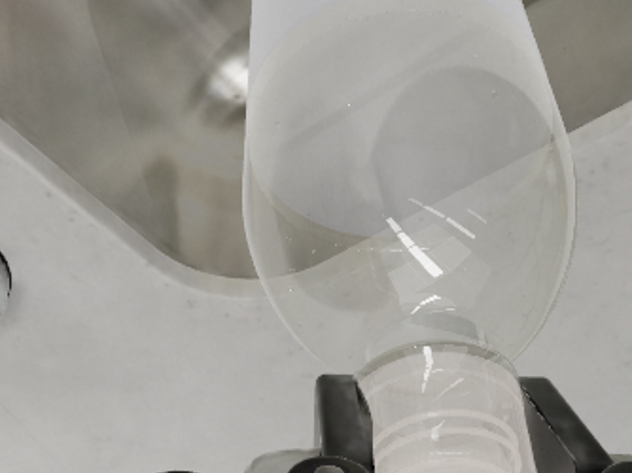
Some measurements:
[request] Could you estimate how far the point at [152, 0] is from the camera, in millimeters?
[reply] About 418 mm.
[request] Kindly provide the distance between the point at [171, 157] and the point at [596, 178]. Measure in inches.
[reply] About 7.1 in.
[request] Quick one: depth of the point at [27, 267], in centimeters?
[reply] About 32.8 cm.
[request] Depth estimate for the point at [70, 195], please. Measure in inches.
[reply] About 12.2 in.
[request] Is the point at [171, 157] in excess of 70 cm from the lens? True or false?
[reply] False.
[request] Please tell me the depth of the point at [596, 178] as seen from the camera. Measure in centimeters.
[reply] About 30.9 cm.
